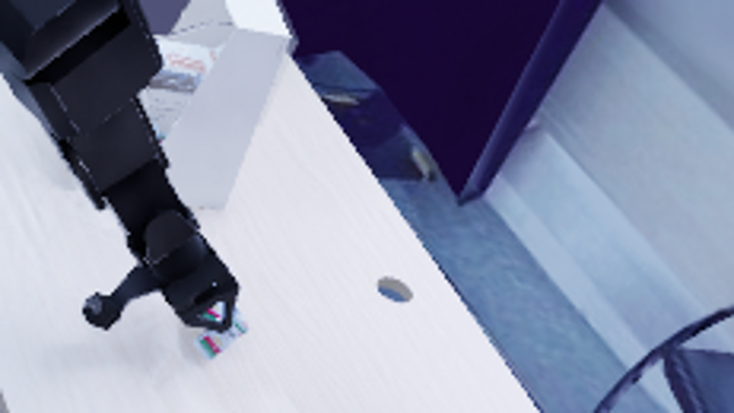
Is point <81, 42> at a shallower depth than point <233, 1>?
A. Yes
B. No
A

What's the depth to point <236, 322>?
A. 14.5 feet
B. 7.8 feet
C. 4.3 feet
C

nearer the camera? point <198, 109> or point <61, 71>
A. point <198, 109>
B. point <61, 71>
B

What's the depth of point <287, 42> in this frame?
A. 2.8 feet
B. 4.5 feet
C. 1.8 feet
B

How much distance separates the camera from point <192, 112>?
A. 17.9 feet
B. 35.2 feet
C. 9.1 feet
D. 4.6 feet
D

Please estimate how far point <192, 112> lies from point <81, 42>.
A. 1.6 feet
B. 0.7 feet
A

